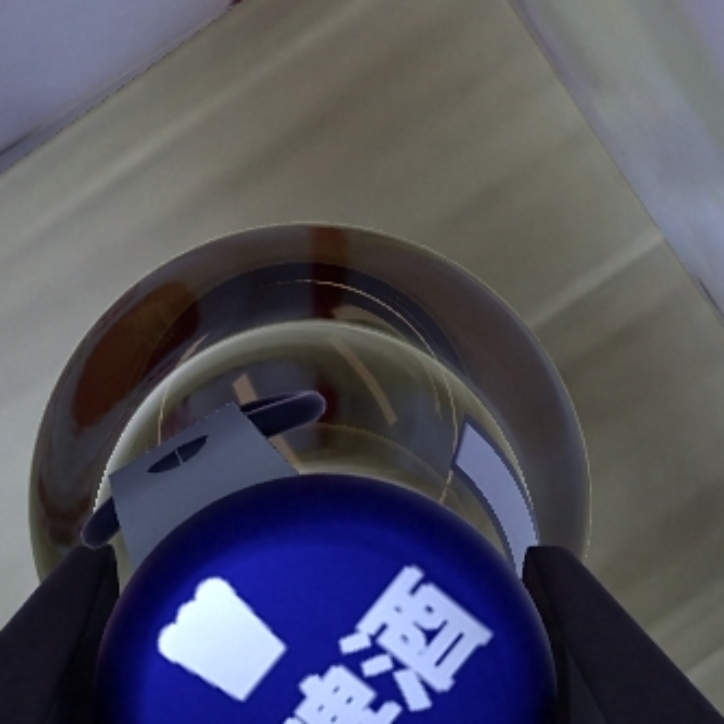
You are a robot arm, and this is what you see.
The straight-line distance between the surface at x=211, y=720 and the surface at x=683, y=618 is 52 cm.
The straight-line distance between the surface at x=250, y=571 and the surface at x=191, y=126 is 49 cm.
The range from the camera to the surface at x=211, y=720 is 9 cm.
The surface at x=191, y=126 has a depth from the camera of 57 cm.
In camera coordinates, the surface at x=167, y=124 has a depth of 57 cm.
